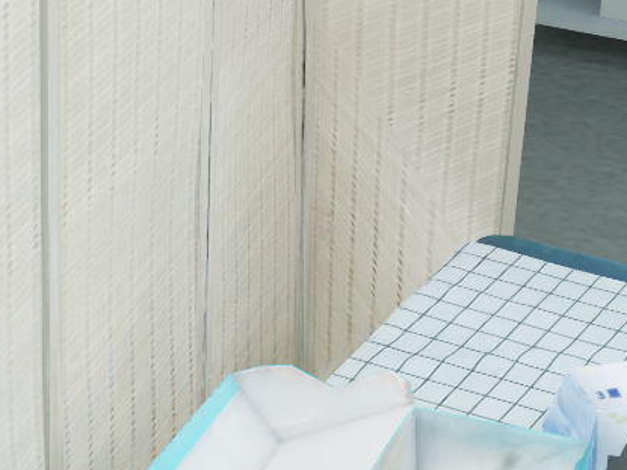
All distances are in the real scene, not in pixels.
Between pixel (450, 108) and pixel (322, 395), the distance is 1.0 meters.
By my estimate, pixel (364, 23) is 3.3 meters from the camera.
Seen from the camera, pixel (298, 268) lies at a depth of 3.4 meters.
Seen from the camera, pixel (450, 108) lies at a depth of 3.5 meters.
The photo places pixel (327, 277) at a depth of 3.4 meters.
